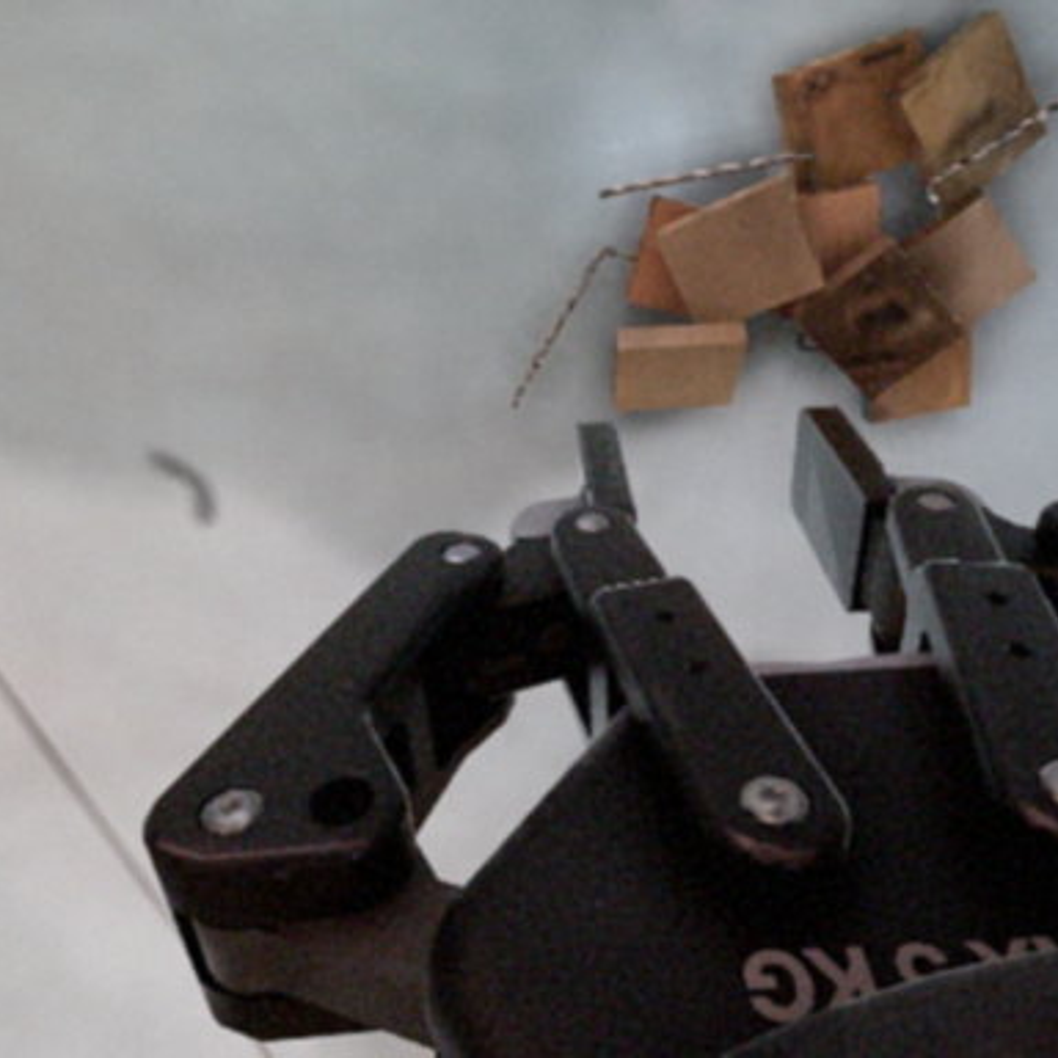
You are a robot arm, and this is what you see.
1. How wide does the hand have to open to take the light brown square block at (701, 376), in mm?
Close to 28 mm.
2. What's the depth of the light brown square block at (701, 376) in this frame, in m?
The light brown square block at (701, 376) sits about 0.203 m away.
